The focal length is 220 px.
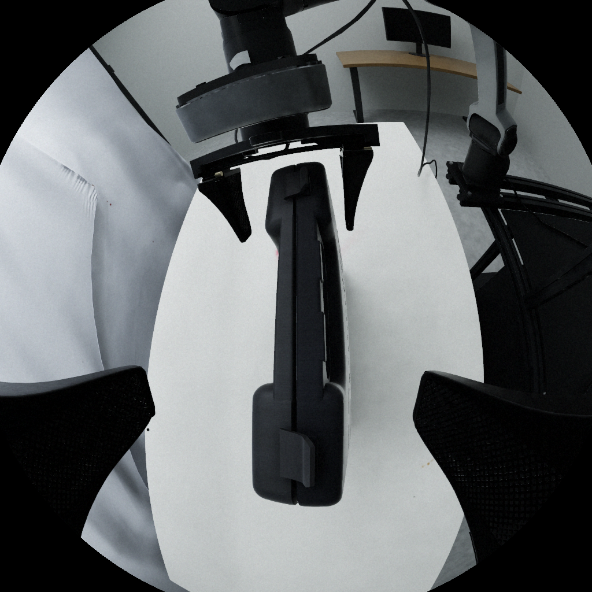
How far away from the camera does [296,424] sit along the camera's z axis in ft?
0.349

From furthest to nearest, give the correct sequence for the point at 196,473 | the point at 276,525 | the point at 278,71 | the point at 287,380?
1. the point at 196,473
2. the point at 276,525
3. the point at 287,380
4. the point at 278,71

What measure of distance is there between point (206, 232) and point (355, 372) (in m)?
0.446

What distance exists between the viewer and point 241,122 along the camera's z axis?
8.4cm

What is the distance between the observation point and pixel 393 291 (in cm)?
33.5

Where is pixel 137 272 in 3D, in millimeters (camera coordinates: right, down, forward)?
(-583, -86, 674)

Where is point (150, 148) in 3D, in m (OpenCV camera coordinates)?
(-0.632, -0.639, 0.674)

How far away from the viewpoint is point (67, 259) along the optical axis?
0.365m

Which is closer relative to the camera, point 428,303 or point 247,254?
point 428,303

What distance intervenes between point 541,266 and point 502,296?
0.273 meters

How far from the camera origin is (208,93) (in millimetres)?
69

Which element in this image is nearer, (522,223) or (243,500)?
(243,500)

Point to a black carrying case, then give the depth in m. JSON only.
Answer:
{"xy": [313, 406], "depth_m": 0.107}

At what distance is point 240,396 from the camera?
1.115 ft

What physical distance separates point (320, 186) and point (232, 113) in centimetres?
9.6

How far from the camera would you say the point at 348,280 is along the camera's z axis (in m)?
0.362

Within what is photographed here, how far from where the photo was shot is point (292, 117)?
0.411 ft

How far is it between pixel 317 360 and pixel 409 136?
2.177 ft
